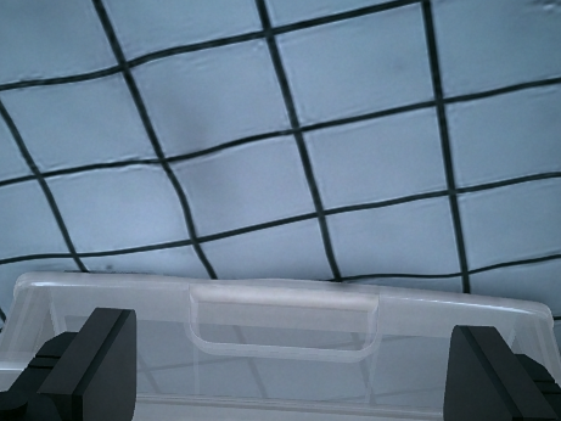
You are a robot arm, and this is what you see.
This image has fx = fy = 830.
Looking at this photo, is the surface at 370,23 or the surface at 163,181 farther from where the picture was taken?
The surface at 163,181.
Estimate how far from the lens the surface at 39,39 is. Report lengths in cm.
Roughly 25.5cm.
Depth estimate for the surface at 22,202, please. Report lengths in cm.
Roughly 30.5cm.
